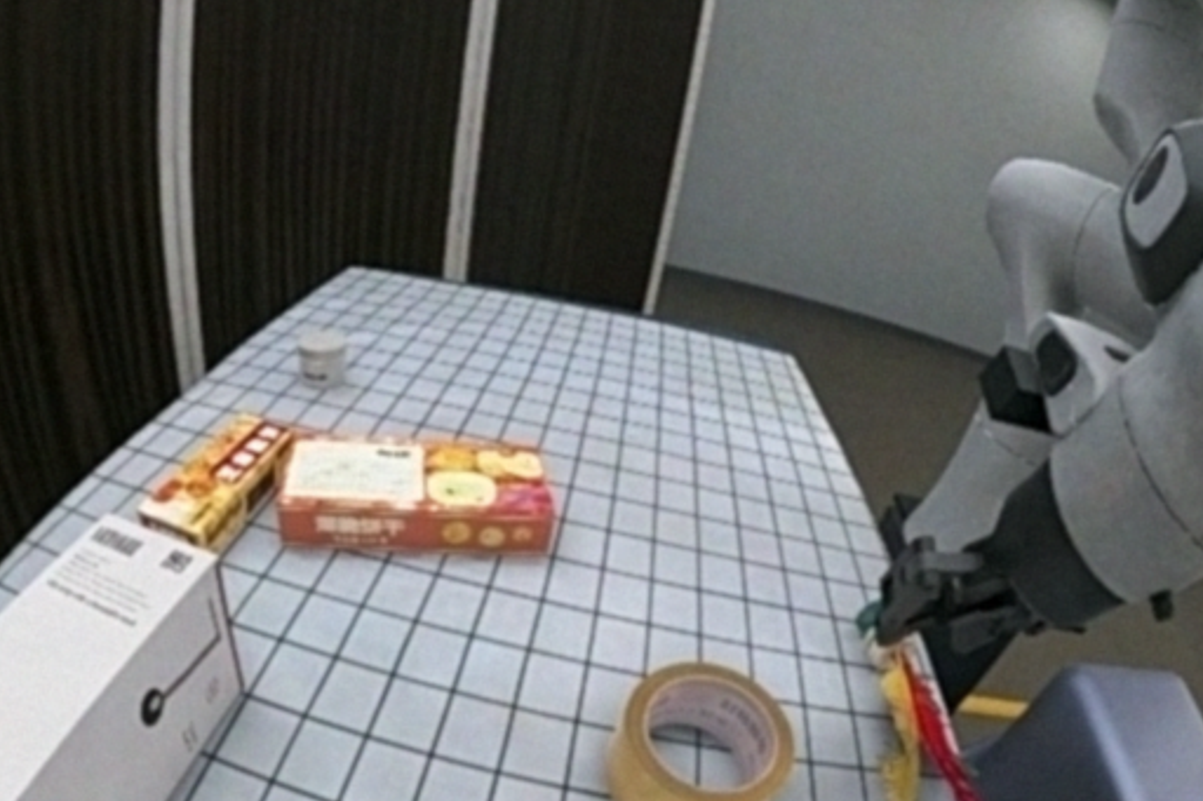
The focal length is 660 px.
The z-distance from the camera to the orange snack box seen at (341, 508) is 44.8 centimeters.
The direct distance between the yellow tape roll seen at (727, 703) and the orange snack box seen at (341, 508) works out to 28.5 centimeters.
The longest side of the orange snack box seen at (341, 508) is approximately 19.9 centimeters.
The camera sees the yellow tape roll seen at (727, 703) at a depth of 35.7 centimeters.
